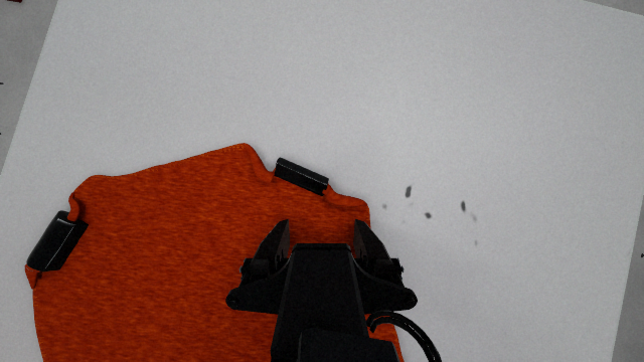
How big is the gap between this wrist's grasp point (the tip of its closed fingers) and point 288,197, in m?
0.04

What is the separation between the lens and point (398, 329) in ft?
0.57

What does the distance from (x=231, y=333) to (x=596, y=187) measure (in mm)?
356

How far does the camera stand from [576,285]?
0.576ft

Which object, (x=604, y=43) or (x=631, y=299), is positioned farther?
(x=631, y=299)

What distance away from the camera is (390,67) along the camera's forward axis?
18.2 cm

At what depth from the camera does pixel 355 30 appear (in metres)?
0.18

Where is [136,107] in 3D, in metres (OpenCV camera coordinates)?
(-0.172, -0.068, 0.179)

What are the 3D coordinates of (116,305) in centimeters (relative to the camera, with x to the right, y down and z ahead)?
(-18.0, 10.9, 16.9)

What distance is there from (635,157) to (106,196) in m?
0.49

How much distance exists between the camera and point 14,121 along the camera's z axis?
2.997ft

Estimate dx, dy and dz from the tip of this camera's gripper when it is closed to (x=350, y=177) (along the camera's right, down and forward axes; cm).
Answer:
(2.7, -4.7, 1.0)

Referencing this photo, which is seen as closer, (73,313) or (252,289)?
(252,289)

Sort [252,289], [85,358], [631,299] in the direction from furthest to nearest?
1. [631,299]
2. [85,358]
3. [252,289]

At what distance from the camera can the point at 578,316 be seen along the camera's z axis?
175 millimetres

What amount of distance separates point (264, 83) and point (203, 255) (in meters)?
0.17

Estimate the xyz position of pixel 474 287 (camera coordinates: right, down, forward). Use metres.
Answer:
(0.138, 0.096, 0.175)

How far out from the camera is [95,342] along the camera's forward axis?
168 mm

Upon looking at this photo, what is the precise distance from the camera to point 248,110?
0.590 ft

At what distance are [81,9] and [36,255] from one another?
22.5 cm

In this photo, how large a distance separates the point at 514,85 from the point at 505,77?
1.1cm

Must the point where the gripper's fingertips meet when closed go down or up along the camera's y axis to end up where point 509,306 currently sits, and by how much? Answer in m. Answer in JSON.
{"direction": "down", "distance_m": 0.069}

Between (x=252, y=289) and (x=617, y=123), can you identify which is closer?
(x=252, y=289)

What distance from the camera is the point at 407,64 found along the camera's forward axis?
0.18 meters

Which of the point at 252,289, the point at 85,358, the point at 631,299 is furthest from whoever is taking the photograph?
the point at 631,299

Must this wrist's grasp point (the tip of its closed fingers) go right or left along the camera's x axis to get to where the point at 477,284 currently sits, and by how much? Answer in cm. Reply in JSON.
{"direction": "right", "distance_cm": 14.1}

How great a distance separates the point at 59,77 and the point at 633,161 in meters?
0.54
